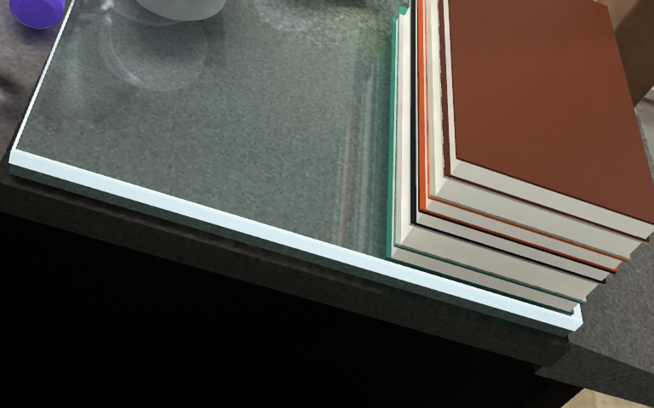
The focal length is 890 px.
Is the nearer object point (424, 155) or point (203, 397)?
point (424, 155)

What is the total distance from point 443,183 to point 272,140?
0.306 ft

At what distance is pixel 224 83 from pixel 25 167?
10.4 cm

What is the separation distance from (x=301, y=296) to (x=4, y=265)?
0.418 ft

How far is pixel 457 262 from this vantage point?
0.36 m

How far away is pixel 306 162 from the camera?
389 millimetres

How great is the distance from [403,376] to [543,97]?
148 mm

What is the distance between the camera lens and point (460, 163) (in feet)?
1.04

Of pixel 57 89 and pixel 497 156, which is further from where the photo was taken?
pixel 57 89

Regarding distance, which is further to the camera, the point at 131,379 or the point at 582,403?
the point at 582,403

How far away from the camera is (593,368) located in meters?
0.40

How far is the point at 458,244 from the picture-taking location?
0.35m

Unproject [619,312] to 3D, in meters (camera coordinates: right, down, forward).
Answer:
(0.136, 0.050, 0.414)

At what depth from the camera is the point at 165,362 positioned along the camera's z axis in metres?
0.43

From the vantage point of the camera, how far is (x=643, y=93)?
47.6 centimetres

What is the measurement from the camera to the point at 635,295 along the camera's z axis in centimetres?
42.8

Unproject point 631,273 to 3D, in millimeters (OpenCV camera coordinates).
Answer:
(149, 34, 438)
